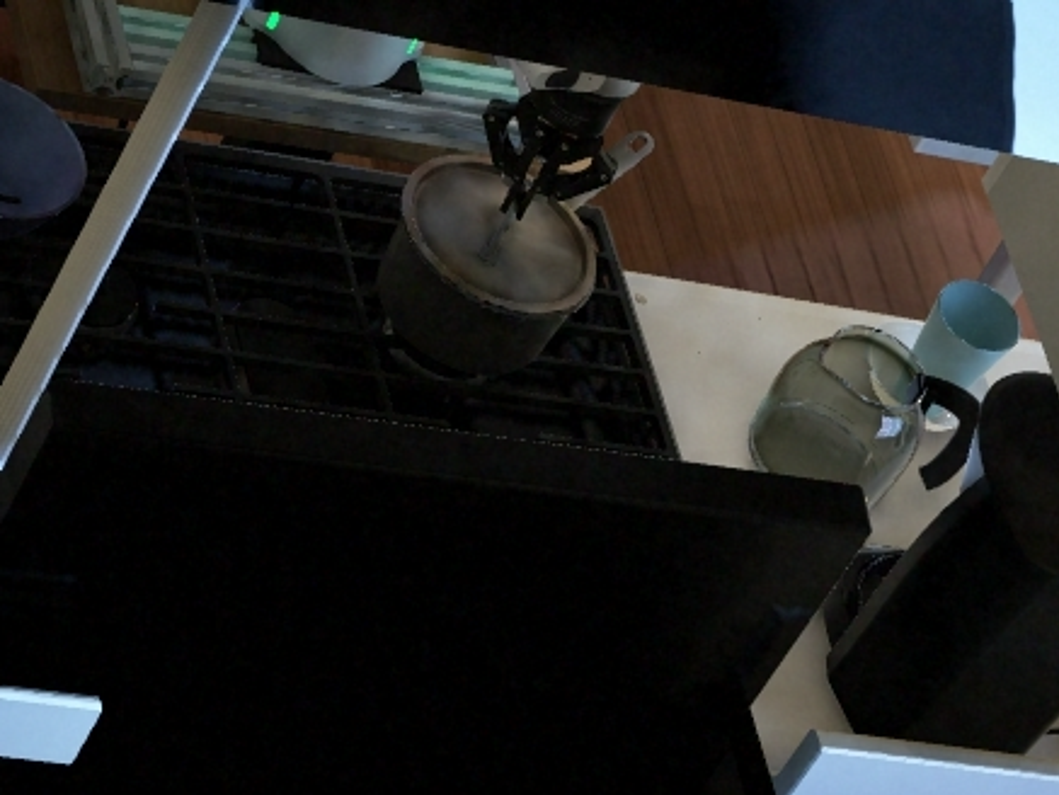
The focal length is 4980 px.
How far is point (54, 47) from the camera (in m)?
4.728
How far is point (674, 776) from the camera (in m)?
4.441
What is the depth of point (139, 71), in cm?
470.0
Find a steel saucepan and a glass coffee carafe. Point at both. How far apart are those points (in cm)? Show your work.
Steel saucepan: pixel (485, 325), depth ≈ 446.9 cm
Glass coffee carafe: pixel (861, 403), depth ≈ 459.0 cm
Offset in the image plane ≈ 34.9 cm
Depth offset = 459.0 − 446.9 = 12.1 cm
Straight-line distance = √(offset in the image plane² + depth offset²) = √(34.9² + 12.1²) = 36.9 cm
